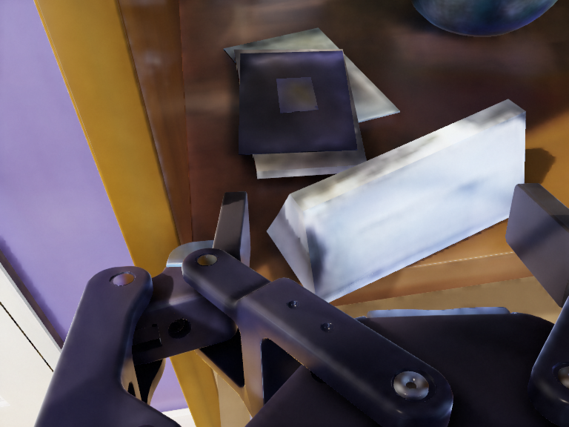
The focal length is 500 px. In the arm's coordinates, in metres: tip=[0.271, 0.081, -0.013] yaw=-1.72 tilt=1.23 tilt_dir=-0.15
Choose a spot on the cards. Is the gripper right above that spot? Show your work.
Cards: pixel (310, 92)
Where the gripper would land: (370, 233)
Gap right in the image: about -0.018 m
Gap up in the image: about 0.084 m
Image right, in the arm's axes = (cos(yaw), sin(yaw)) = (cos(-1.72), sin(-1.72)) = (-0.149, -0.989)
Image up, in the arm's axes = (-sin(yaw), cos(yaw)) = (0.989, -0.149)
Move = gap right * image right + gap up * image up = -0.018 * (-0.149, -0.989) + 0.084 * (0.989, -0.149) = (0.086, 0.005) m
Goal = tip + move = (0.271, 0.081) + (0.086, 0.005) = (0.357, 0.086) m
Distance to move = sqrt(0.086^2 + 0.005^2) = 0.086 m
Lined up (within 0.02 m)? 0.086 >= 0.02, so no
